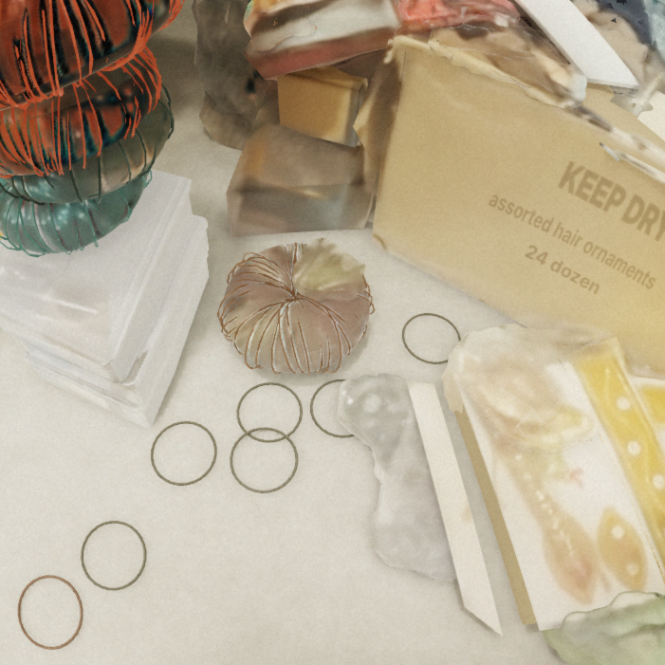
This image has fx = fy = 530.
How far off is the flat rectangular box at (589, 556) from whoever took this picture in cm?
32.8
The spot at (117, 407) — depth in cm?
40.8
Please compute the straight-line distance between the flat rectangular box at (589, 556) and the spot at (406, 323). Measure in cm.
26.1
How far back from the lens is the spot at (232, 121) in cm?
61.0
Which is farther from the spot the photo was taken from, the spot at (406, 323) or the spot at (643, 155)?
spot at (406, 323)
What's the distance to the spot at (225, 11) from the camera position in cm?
47.7
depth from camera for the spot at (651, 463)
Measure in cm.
35.5
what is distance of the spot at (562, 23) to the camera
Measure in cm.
32.4
